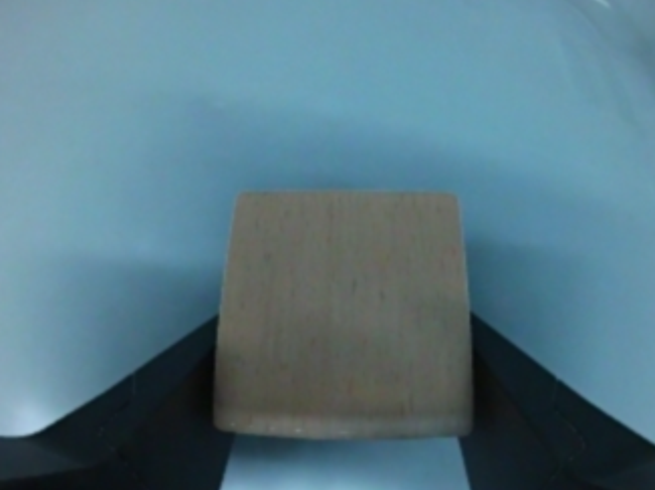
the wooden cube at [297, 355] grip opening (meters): 0.04
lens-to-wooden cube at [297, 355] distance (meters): 0.06
